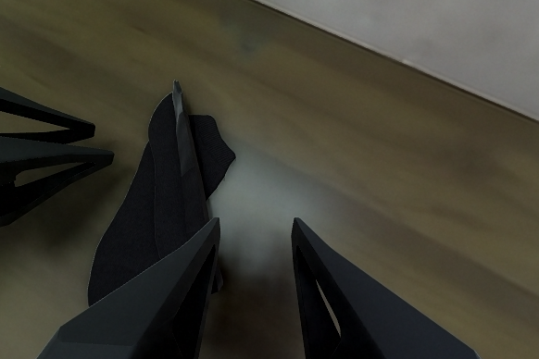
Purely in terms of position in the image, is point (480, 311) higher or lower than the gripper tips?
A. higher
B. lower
B
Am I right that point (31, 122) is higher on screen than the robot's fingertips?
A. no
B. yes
B
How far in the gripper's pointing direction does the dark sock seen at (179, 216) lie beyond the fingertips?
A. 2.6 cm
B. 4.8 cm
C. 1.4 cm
B
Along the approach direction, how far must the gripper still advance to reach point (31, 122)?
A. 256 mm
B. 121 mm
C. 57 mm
B
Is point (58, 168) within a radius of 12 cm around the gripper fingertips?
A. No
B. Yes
A
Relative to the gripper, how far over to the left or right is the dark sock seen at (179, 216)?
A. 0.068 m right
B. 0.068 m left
B
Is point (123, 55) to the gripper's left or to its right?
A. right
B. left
B
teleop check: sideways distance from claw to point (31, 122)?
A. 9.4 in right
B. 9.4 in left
B
